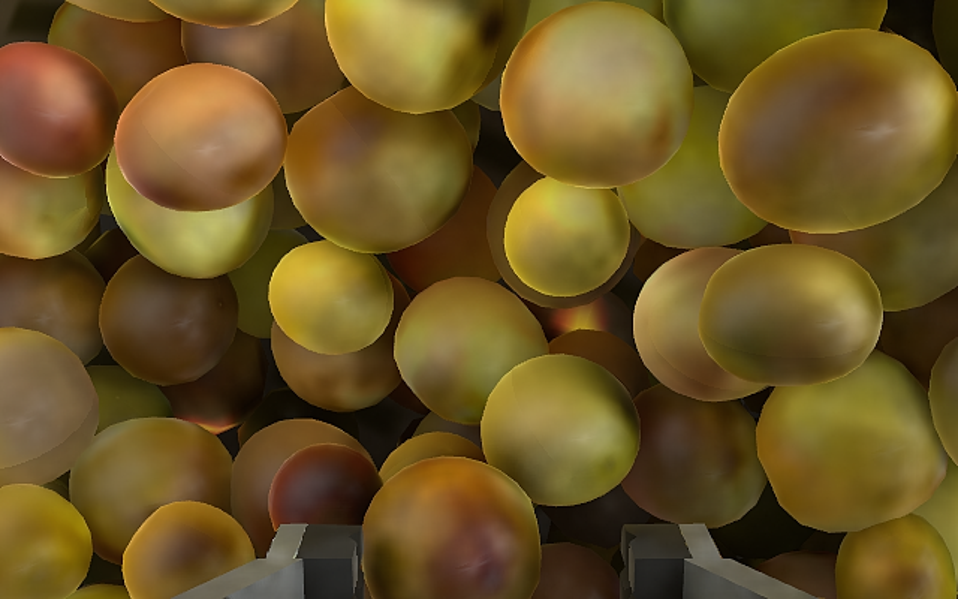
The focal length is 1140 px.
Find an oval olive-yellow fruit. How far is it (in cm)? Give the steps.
Position in the image: (836, 166)
Edges: (838, 30), (838, 232)
Apparent size = 232 − 30 = 202 px
Physical size ≈ 3.0 cm
Distance from the camera = focal length × physical size / apparent size = 1140 × 3.0 / 202 = 16.9 cm
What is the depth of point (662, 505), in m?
0.232
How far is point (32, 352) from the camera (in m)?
0.240
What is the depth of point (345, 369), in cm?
26.1
